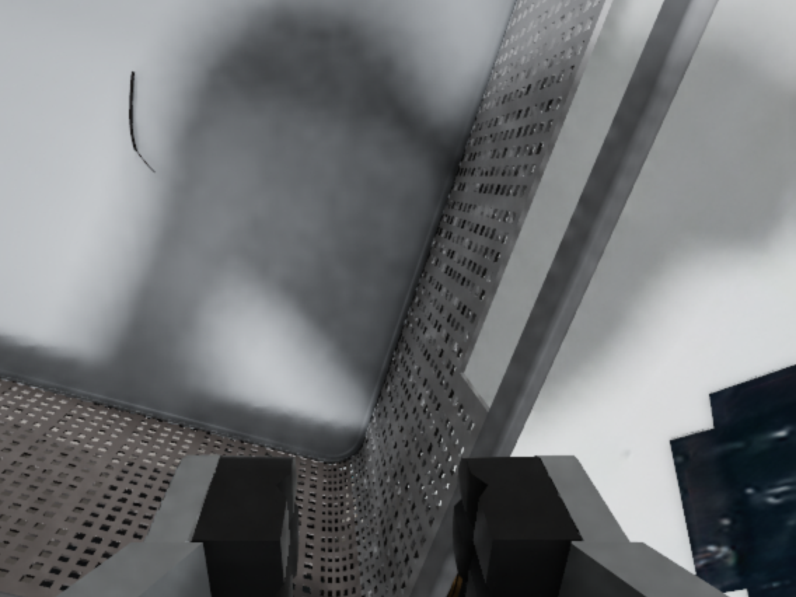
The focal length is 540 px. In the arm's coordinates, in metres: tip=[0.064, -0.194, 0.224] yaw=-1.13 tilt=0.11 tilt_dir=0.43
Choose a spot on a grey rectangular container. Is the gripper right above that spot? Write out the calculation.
Grey rectangular container: at (302, 321)
Going straight down, the gripper lands at: (356, 265)
Error right in the picture ≈ -0.025 m
Error up in the picture ≈ -0.026 m
Picture right, in the arm's axes = (cos(yaw), sin(yaw)) = (cos(-1.13), sin(-1.13)) = (0.427, -0.904)
Picture up, in the arm's axes = (-sin(yaw), cos(yaw)) = (0.904, 0.427)
Move = error right · picture right + error up · picture up = -0.025 · (0.427, -0.904) + (-0.026) · (0.904, 0.427) = (-0.034, 0.011) m
Goal = tip + move = (0.064, -0.194) + (-0.034, 0.011) = (0.030, -0.183) m
Distance to move = √((-0.034)² + 0.011²) = 0.036 m
Lined up (within 0.02 m)? 0.036 ≥ 0.02, so no
